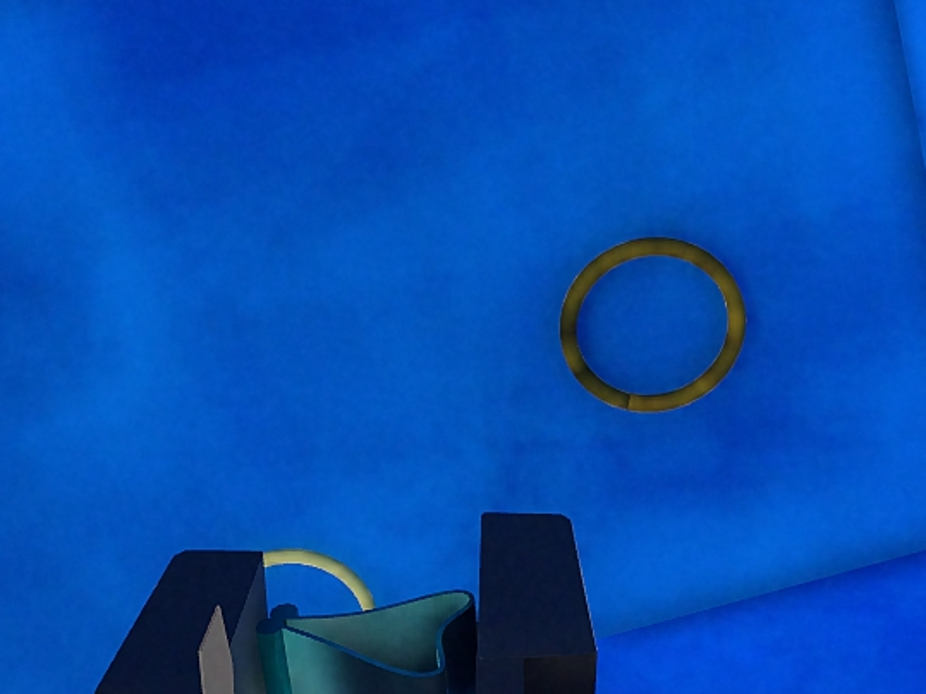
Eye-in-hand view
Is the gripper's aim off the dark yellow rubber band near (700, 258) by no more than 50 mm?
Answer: yes
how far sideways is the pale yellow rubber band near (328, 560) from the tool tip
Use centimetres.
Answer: 1.0 cm to the left
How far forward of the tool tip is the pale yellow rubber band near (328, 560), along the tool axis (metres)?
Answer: 0.038 m
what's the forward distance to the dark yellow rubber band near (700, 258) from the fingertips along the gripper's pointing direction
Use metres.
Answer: 0.036 m
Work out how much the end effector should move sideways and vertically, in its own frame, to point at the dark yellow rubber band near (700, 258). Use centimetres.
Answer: 3.2 cm to the right, 2.0 cm up
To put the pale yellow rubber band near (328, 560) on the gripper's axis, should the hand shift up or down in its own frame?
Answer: down
